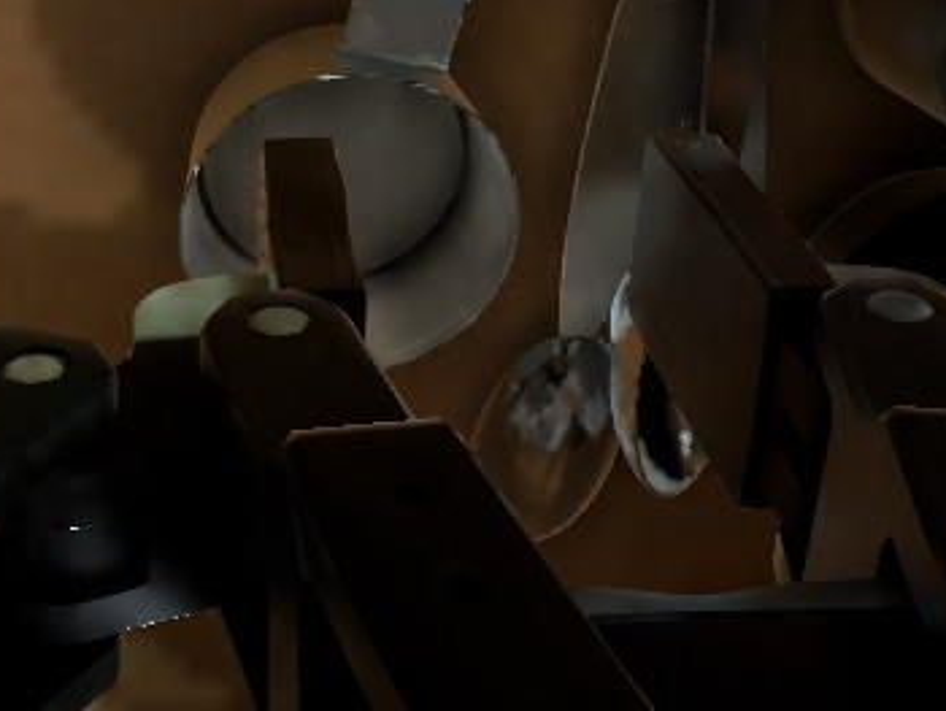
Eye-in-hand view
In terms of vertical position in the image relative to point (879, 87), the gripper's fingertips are further down.
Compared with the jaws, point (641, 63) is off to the right.
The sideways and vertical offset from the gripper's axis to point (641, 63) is 5 cm right and 2 cm down.
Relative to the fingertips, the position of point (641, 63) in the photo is higher.
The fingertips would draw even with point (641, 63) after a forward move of 11 cm.
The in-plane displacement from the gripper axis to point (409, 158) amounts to 1 cm right and 4 cm down.
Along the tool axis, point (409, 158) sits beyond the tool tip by 12 cm.
